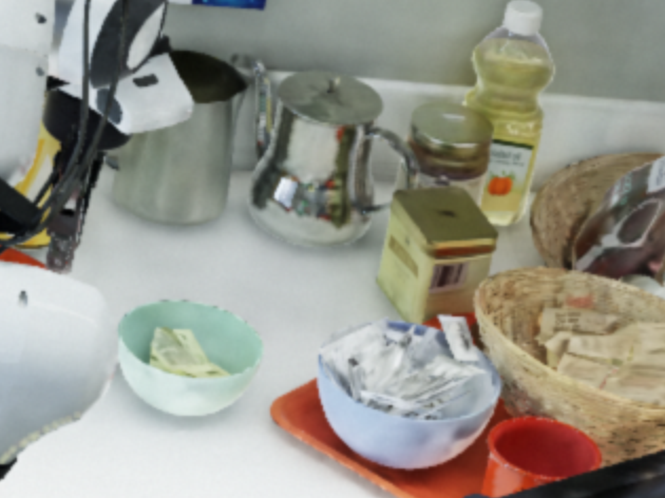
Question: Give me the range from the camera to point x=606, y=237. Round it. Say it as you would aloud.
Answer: Four hundred fifty-nine centimetres

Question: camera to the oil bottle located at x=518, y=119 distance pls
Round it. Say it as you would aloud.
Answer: Four hundred sixty-five centimetres

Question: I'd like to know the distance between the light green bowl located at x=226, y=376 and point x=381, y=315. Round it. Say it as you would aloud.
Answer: Twenty-seven centimetres

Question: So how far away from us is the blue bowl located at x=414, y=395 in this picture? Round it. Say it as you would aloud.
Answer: Four hundred thirty-one centimetres

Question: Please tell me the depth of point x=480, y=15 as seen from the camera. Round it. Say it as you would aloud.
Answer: Four hundred sixty-eight centimetres

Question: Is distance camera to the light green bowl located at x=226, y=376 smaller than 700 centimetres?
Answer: Yes

